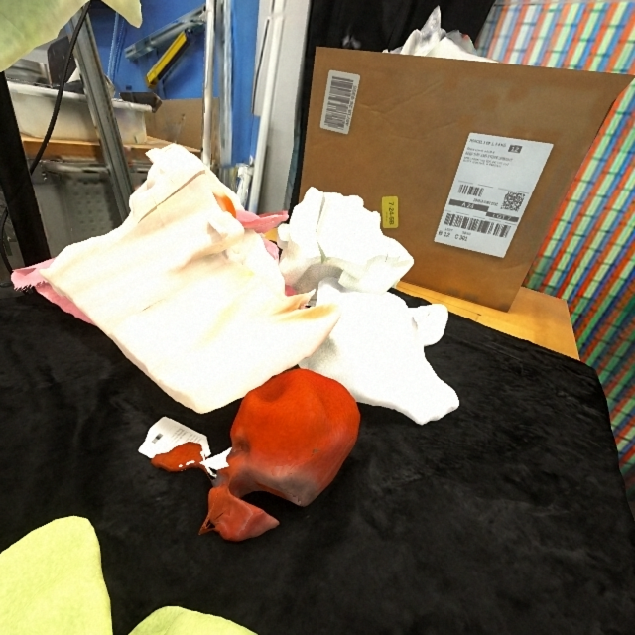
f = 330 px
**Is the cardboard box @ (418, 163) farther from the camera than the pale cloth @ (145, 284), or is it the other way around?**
cardboard box

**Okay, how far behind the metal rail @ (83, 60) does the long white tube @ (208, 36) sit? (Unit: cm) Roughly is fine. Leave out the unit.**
34

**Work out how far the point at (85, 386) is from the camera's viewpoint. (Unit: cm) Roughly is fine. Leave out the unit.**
26

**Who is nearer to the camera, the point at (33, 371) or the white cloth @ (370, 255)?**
point at (33, 371)

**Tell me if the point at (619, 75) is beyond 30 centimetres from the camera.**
yes

